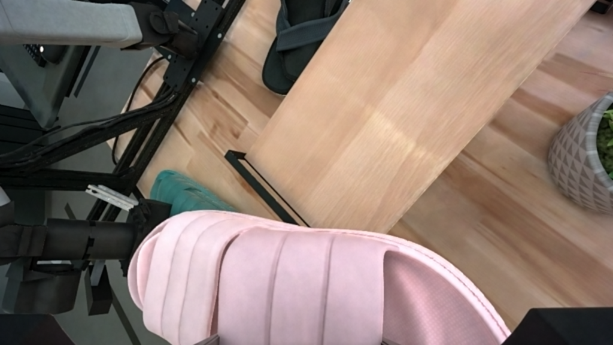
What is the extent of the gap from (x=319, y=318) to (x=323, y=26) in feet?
1.509

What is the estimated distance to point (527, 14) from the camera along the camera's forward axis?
25.8 cm

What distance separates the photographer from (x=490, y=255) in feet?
1.249

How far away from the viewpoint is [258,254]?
141 millimetres

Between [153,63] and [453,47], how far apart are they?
0.682 meters

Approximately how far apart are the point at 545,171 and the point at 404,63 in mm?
229

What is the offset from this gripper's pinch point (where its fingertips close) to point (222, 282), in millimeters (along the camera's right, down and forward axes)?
(-32, -31, -7)

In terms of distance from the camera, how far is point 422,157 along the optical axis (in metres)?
0.289

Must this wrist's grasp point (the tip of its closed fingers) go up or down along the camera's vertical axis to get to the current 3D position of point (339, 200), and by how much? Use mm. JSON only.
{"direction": "up", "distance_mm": 51}

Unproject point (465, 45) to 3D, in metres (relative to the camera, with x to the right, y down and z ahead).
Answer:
(0.150, -0.120, 0.279)

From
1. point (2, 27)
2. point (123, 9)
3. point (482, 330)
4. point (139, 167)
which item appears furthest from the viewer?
point (139, 167)

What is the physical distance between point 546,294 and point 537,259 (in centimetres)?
4.1

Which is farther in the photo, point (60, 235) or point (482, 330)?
point (60, 235)

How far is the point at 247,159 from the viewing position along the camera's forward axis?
0.387 metres

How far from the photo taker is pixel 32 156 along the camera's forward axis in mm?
530

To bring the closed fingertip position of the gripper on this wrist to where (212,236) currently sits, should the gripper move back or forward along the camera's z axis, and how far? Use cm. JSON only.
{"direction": "forward", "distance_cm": 4.4}

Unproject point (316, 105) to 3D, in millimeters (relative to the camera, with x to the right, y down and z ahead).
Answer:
(12, -78, 346)

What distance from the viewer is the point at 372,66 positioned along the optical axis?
31.9cm

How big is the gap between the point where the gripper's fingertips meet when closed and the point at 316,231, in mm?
55

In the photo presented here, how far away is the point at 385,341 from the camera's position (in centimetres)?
12.0

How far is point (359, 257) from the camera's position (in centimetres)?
13.3

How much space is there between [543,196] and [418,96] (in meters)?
0.217

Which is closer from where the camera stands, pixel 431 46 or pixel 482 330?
pixel 482 330

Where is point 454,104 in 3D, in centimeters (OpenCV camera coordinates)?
(13.9, -6.4, 27.9)

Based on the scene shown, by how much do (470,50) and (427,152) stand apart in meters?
0.102

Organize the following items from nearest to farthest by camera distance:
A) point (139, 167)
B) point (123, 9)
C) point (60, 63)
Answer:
point (123, 9)
point (139, 167)
point (60, 63)

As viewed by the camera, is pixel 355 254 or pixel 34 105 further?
pixel 34 105
